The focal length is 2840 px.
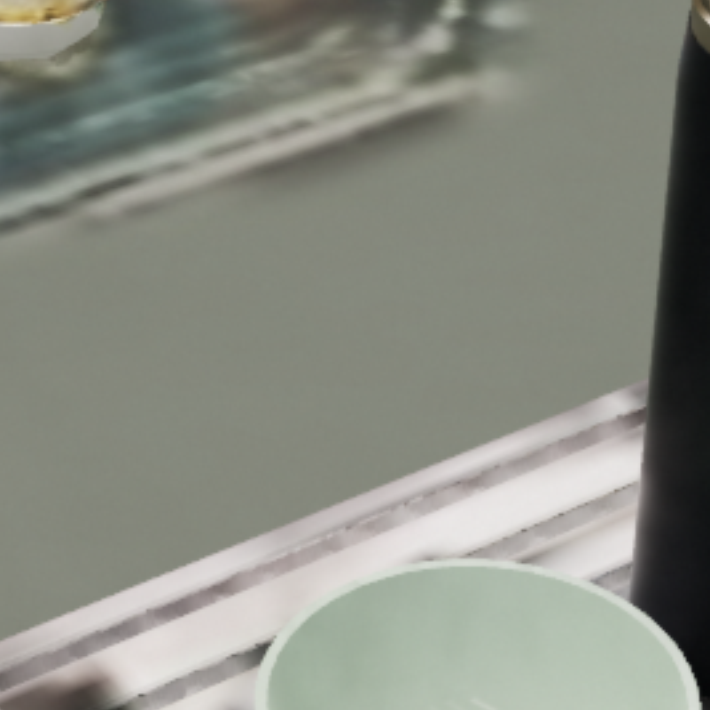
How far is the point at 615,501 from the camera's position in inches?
34.26

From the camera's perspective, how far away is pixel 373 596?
739 mm

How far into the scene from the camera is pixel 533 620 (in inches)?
29.37

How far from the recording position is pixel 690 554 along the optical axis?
0.754 meters

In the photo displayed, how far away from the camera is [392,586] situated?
0.740 metres

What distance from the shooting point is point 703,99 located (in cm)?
68.7

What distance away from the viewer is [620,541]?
843 mm

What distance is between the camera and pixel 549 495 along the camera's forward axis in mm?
860
